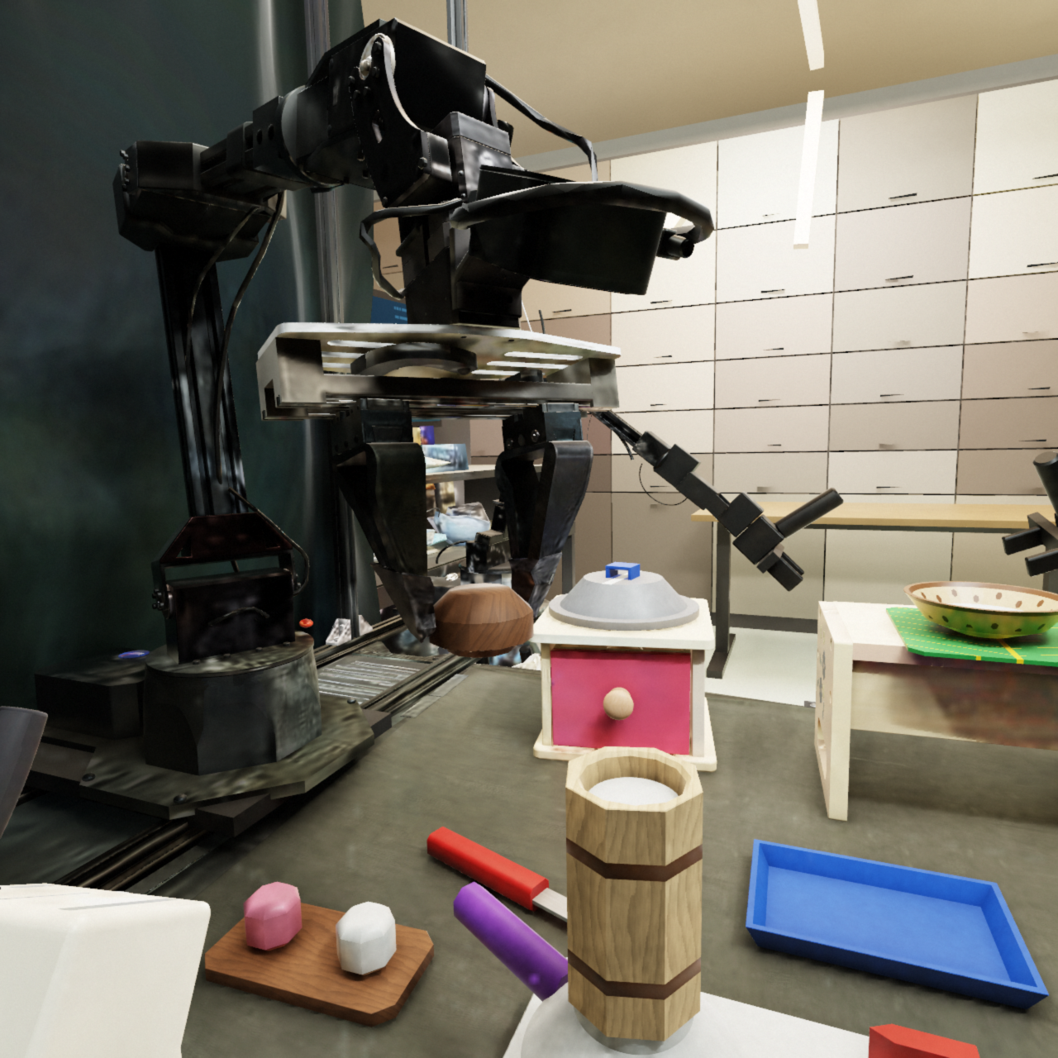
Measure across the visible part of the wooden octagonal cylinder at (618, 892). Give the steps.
True size ≈ 4.2 cm
Opposite edges: (567, 892), (701, 894)
Size in the image = √((701 - 567)² + (894 - 892)²) = 134 px
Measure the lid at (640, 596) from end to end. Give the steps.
True size ≈ 12.1 cm
Opposite edges: (558, 596), (685, 596)
Size in the image = 685 - 558 = 127 px
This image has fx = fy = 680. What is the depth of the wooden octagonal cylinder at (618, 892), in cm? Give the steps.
Depth = focal length × true size / size in the image = 680 × 4.2 / 134 = 21.3 cm
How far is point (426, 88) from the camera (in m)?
0.274
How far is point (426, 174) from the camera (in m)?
0.246
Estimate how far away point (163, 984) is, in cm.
21.5
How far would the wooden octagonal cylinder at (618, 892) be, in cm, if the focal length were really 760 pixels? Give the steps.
Depth = focal length × true size / size in the image = 760 × 4.2 / 134 = 23.8 cm
